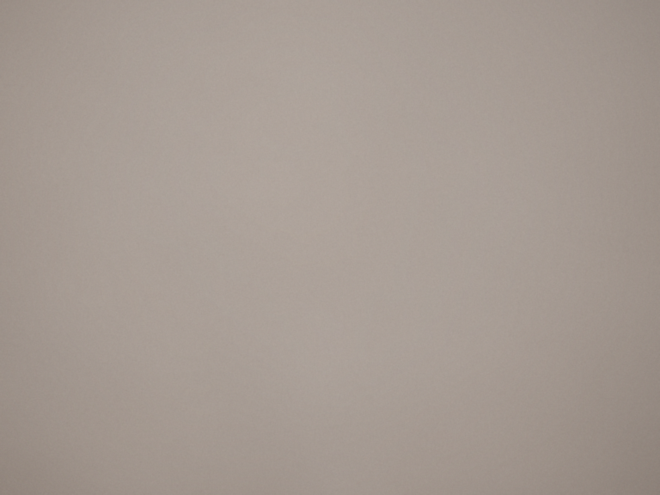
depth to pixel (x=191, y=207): 107.6 cm.
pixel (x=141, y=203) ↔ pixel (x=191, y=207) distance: 4.1 cm.
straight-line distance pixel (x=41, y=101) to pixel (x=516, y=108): 35.4 cm.
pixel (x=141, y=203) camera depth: 108.6 cm.
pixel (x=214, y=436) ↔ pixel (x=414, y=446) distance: 18.0 cm.
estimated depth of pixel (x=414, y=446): 118.3 cm.
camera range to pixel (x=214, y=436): 123.5 cm.
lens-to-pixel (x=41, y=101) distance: 104.7 cm.
